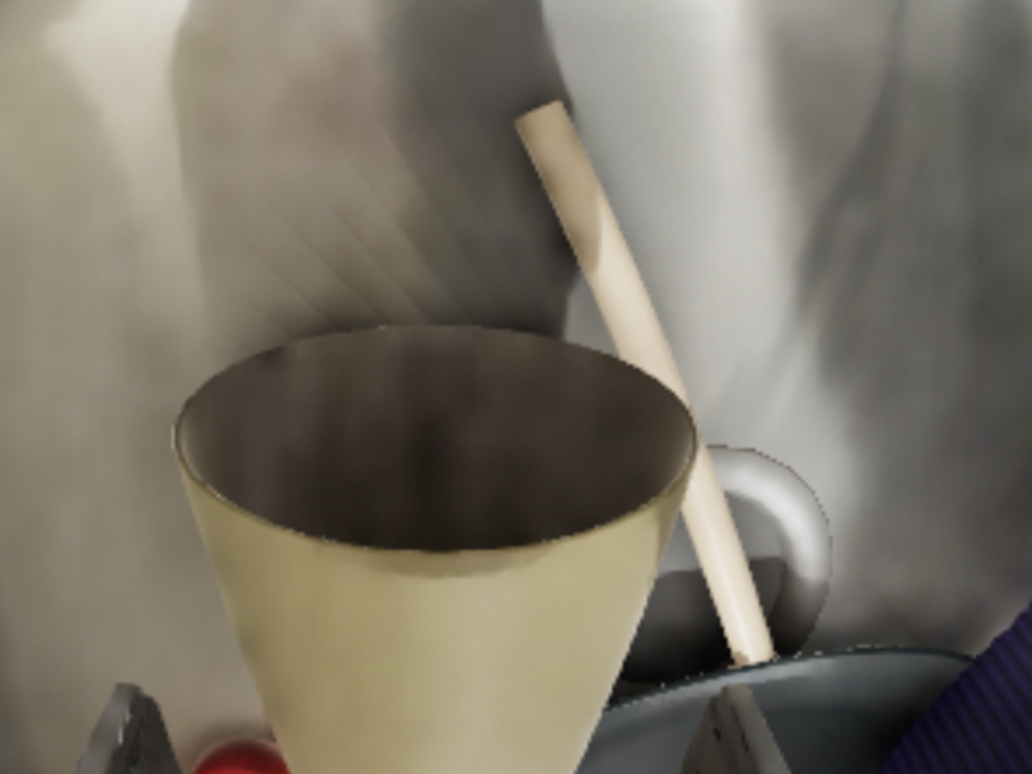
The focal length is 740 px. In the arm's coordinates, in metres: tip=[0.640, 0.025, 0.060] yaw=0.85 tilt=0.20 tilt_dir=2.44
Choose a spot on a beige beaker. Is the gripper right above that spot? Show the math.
Beige beaker: at (428, 541)
Where the gripper would land: (430, 567)
Offset right in the picture ~ 0.000 m
Offset up in the picture ~ 0.006 m
Picture right, in the arm's axes = (cos(yaw), sin(yaw)) = (cos(0.85), sin(0.85)) = (0.660, 0.751)
Picture up, in the arm's axes = (-sin(yaw), cos(yaw)) = (-0.751, 0.660)
Move = offset right * picture right + offset up * picture up = 0.000 * (0.660, 0.751) + 0.006 * (-0.751, 0.660) = (-0.005, 0.004) m
Target = tip + move = (0.640, 0.025) + (-0.005, 0.004) = (0.635, 0.029) m
Length of the move = sqrt((-0.005)**2 + 0.004**2) = 0.006 m
Lined up (within 0.02 m)? 0.006 < 0.02, so yes
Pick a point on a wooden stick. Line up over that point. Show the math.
Wooden stick: at (634, 334)
Where the gripper would land: (430, 567)
Offset right in the picture ~ 0.042 m
Offset up in the picture ~ 0.057 m
Picture right, in the arm's axes = (cos(yaw), sin(yaw)) = (cos(0.85), sin(0.85)) = (0.660, 0.751)
Picture up, in the arm's axes = (-sin(yaw), cos(yaw)) = (-0.751, 0.660)
Move = offset right * picture right + offset up * picture up = 0.042 * (0.660, 0.751) + 0.057 * (-0.751, 0.660) = (-0.015, 0.069) m
Target = tip + move = (0.640, 0.025) + (-0.015, 0.069) = (0.625, 0.094) m
Length of the move = sqrt((-0.015)**2 + 0.069**2) = 0.071 m
Lined up before the move (within 0.02 m)? 0.071 >= 0.02, so no
